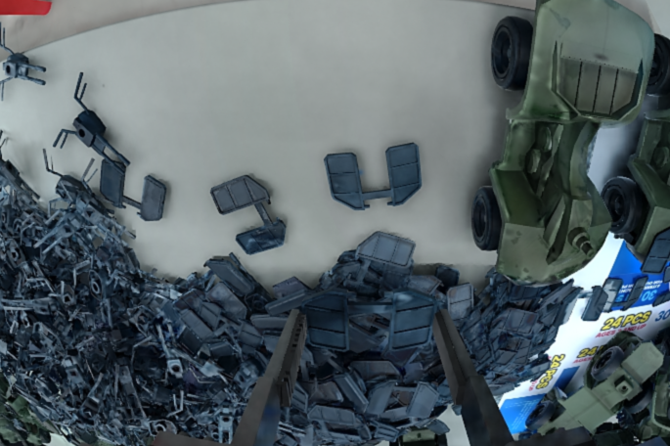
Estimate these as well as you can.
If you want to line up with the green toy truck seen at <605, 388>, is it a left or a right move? right
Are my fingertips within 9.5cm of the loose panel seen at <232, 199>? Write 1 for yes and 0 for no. 0
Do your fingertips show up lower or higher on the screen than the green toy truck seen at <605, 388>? higher
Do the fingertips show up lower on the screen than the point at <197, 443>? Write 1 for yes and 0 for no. 0
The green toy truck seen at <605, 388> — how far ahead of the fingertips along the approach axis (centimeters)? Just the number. 10.3
